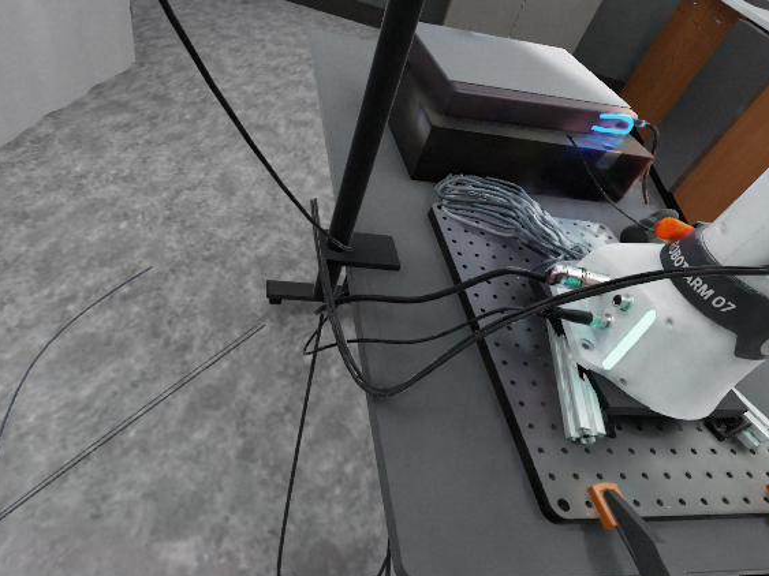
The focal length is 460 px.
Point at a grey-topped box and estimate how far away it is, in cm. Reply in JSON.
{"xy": [473, 66], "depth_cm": 73.7}
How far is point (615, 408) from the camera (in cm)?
44.5
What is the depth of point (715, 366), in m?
0.408
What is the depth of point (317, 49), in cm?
103.0
